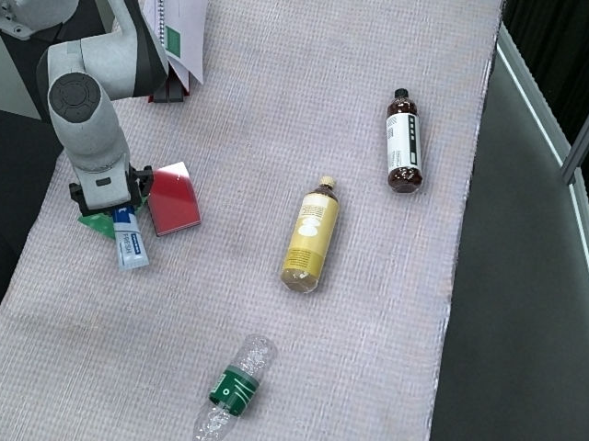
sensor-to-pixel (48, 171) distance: 2.3 m
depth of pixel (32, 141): 2.4 m
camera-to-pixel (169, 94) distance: 1.8 m
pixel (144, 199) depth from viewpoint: 1.7 m
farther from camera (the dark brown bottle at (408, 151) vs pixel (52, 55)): the dark brown bottle at (408, 151)
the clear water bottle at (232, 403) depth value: 1.5 m
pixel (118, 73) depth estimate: 1.4 m
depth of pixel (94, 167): 1.4 m
